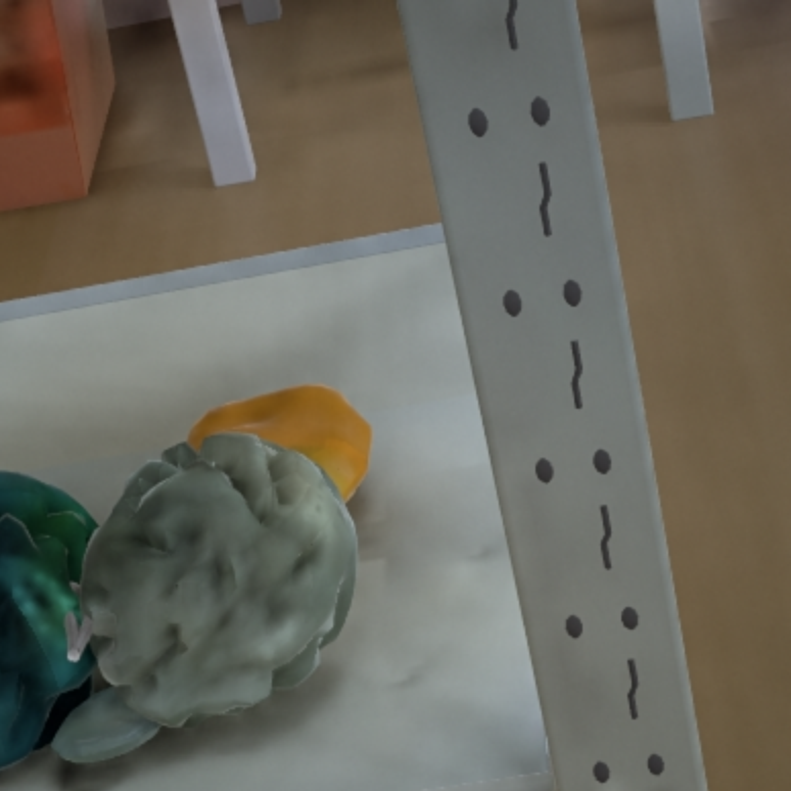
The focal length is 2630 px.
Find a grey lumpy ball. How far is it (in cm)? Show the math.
Pixel: (266, 536)
Opposite edges: (196, 725), (230, 431)
Apparent size = sqrt((230 - 196)^2 + (725 - 431)^2) = 296 px
True size ≈ 10.9 cm
Distance from the camera = focal length * true size / apparent size = 2630 * 10.9 / 296 = 96.8 cm
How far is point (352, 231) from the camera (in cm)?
257.6
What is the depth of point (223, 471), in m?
0.964
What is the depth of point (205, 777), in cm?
96.0
